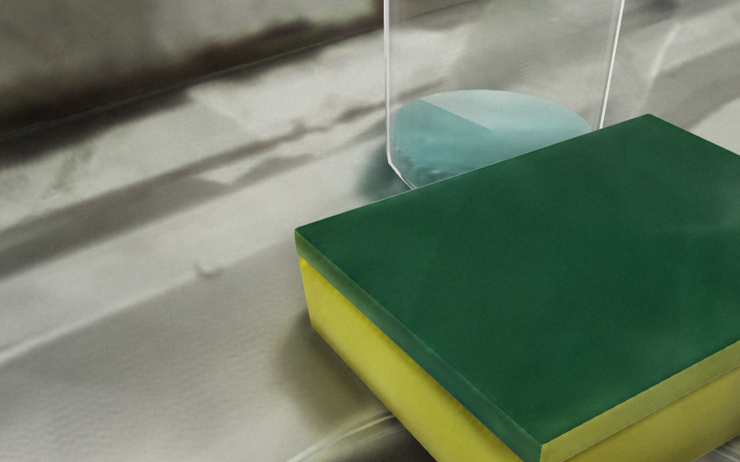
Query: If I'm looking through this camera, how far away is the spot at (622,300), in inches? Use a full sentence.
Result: The camera depth at the spot at (622,300) is 7 inches.
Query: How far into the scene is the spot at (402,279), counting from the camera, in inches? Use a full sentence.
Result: The spot at (402,279) has a depth from the camera of 8 inches.
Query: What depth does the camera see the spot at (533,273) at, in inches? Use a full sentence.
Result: In camera coordinates, the spot at (533,273) has a depth of 8 inches.
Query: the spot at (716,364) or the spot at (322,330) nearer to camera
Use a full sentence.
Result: Between the spot at (716,364) and the spot at (322,330), the one that comes first in depth is the spot at (716,364).
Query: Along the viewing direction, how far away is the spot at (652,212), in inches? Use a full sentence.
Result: The distance between the lens and the spot at (652,212) is 9 inches.
